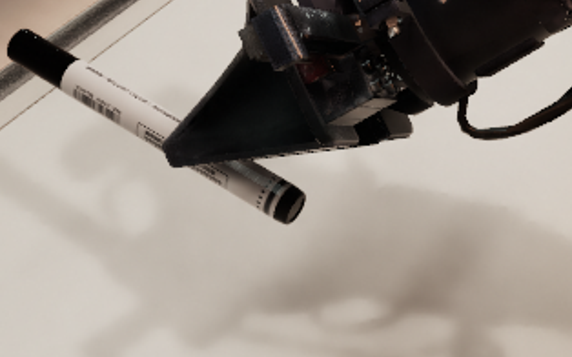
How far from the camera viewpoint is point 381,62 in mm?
367

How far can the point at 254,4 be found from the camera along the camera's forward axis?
363 millimetres

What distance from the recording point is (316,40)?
1.144 ft

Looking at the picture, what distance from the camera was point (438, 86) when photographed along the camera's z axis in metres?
0.362

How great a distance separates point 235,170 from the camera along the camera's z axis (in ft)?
1.339

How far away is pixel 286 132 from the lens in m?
0.390

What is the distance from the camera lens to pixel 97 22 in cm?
59.2

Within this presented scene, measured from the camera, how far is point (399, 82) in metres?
0.388
